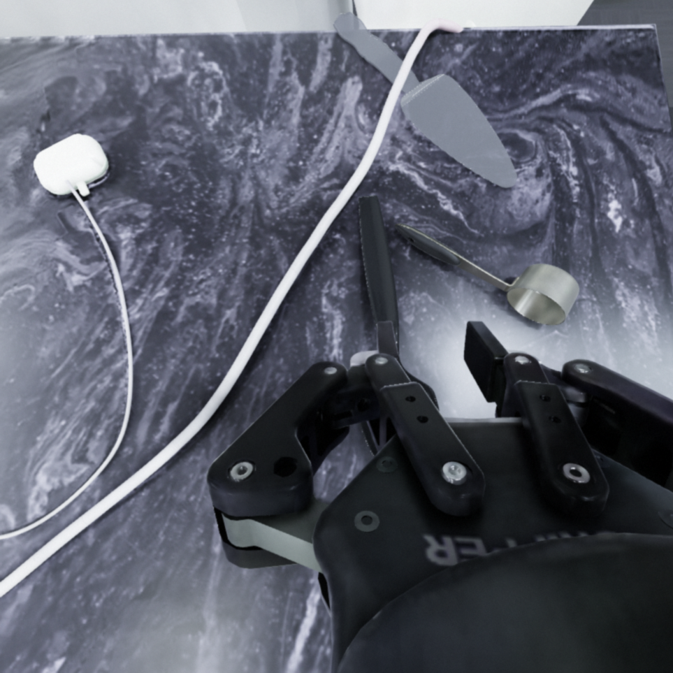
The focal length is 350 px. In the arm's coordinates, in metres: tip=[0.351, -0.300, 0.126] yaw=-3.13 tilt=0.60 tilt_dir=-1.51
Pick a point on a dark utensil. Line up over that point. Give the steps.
Dark utensil: pixel (378, 288)
Spot straight below the gripper: (408, 357)
Error right in the picture ~ -0.022 m
Error up in the picture ~ 0.050 m
Picture right, in the arm's axes = (cos(yaw), sin(yaw)) = (cos(-3.13), sin(-3.13)) = (-1.000, -0.012)
Picture up, in the arm's axes = (-sin(yaw), cos(yaw)) = (0.012, -1.000)
Move = error right * picture right + error up * picture up = -0.022 * (-1.000, -0.012) + 0.050 * (0.012, -1.000) = (0.023, -0.050) m
Goal = tip + move = (0.351, -0.300) + (0.023, -0.050) = (0.374, -0.350) m
Distance to move = sqrt(0.023**2 + (-0.050)**2) = 0.055 m
Lined up before moving (within 0.02 m)? 0.055 >= 0.02, so no
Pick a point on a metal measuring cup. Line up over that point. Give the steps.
Metal measuring cup: pixel (556, 293)
Spot straight below the gripper: (408, 357)
Error right in the picture ~ 0.096 m
Error up in the picture ~ 0.036 m
Picture right, in the arm's axes = (cos(yaw), sin(yaw)) = (cos(-3.13), sin(-3.13)) = (-1.000, -0.012)
Picture up, in the arm's axes = (-sin(yaw), cos(yaw)) = (0.012, -1.000)
Move = error right * picture right + error up * picture up = 0.096 * (-1.000, -0.012) + 0.036 * (0.012, -1.000) = (-0.096, -0.037) m
Goal = tip + move = (0.351, -0.300) + (-0.096, -0.037) = (0.255, -0.337) m
Distance to move = sqrt((-0.096)**2 + (-0.037)**2) = 0.103 m
Lined up before moving (within 0.02 m)? 0.103 >= 0.02, so no
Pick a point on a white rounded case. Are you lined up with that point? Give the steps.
White rounded case: pixel (69, 159)
Spot straight below the gripper: (408, 357)
Error right in the picture ~ -0.286 m
Error up in the picture ~ 0.171 m
Picture right, in the arm's axes = (cos(yaw), sin(yaw)) = (cos(-3.13), sin(-3.13)) = (-1.000, -0.012)
Picture up, in the arm's axes = (-sin(yaw), cos(yaw)) = (0.012, -1.000)
Move = error right * picture right + error up * picture up = -0.286 * (-1.000, -0.012) + 0.171 * (0.012, -1.000) = (0.288, -0.168) m
Goal = tip + move = (0.351, -0.300) + (0.288, -0.168) = (0.639, -0.468) m
Distance to move = sqrt(0.288**2 + (-0.168)**2) = 0.333 m
Lined up (within 0.02 m)? 0.333 >= 0.02, so no
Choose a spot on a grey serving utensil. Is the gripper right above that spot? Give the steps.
Grey serving utensil: pixel (462, 121)
Spot straight below the gripper: (408, 357)
Error right in the picture ~ 0.055 m
Error up in the picture ~ 0.203 m
Picture right, in the arm's axes = (cos(yaw), sin(yaw)) = (cos(-3.13), sin(-3.13)) = (-1.000, -0.012)
Picture up, in the arm's axes = (-sin(yaw), cos(yaw)) = (0.012, -1.000)
Move = error right * picture right + error up * picture up = 0.055 * (-1.000, -0.012) + 0.203 * (0.012, -1.000) = (-0.053, -0.204) m
Goal = tip + move = (0.351, -0.300) + (-0.053, -0.204) = (0.298, -0.504) m
Distance to move = sqrt((-0.053)**2 + (-0.204)**2) = 0.211 m
Lined up (within 0.02 m)? 0.211 >= 0.02, so no
